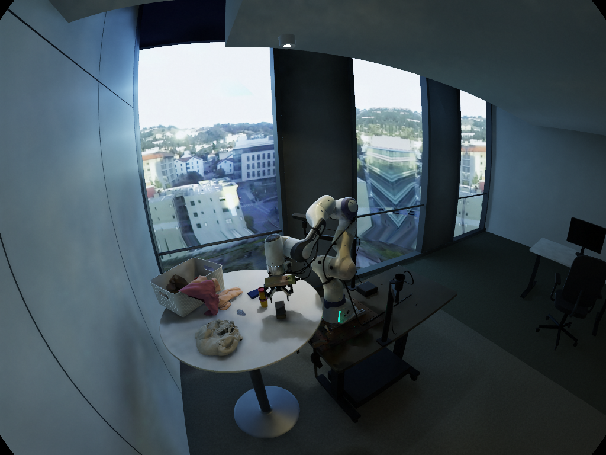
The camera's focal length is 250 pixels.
> how far is it the maroon towel at column 205, row 292 to the peach towel at column 231, row 294
Report lengths in m.
about 0.20 m
> For my depth test, please say which of point column 373, row 371 and the maroon towel at column 205, row 292 is the farther object.
point column 373, row 371
> Compute the depth difference, the peach towel at column 231, row 294 minus point column 65, row 121. Report lengths in m.
about 0.71 m
